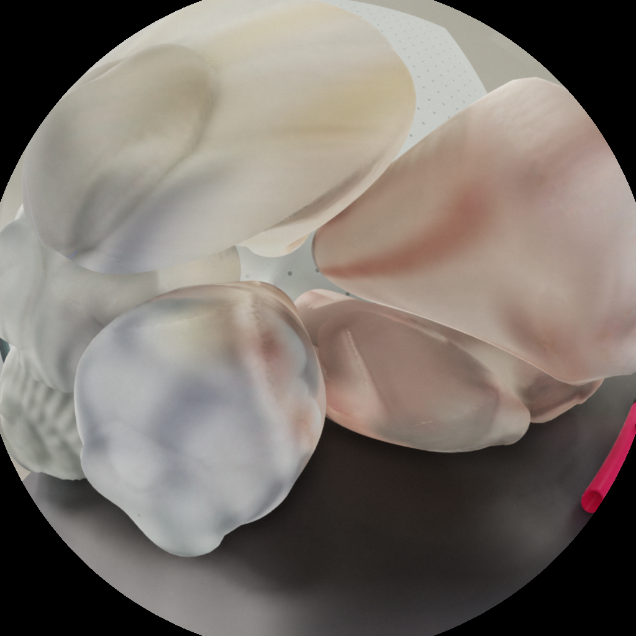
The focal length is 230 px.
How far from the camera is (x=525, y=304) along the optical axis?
0.021 metres

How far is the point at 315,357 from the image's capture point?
6.9cm

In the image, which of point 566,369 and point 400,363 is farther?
point 400,363

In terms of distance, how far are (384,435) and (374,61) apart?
9.2 centimetres

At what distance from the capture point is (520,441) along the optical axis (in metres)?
0.058

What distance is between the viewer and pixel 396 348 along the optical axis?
0.221 ft

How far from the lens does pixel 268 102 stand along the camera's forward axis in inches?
0.82

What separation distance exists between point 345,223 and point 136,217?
8.1 centimetres

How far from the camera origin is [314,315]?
10.6 centimetres

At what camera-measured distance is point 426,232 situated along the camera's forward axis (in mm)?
39

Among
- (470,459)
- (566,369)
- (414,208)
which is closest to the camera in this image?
(566,369)

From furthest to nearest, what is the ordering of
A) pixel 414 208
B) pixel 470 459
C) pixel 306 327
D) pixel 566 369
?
pixel 306 327
pixel 470 459
pixel 414 208
pixel 566 369

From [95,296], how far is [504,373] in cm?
12.8

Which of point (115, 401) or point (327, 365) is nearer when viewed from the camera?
point (115, 401)

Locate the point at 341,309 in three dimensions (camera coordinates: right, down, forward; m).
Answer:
(0.010, -0.003, 0.095)

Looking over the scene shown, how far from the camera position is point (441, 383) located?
0.177 feet

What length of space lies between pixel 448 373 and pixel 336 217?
0.272ft

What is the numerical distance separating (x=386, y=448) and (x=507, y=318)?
73 mm

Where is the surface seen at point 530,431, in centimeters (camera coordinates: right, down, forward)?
(8.9, 4.7, 6.0)

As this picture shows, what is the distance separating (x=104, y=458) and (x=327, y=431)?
0.087 metres

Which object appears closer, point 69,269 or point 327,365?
point 69,269

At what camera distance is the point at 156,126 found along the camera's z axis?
16mm

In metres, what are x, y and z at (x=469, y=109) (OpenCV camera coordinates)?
(0.025, -0.035, 0.022)
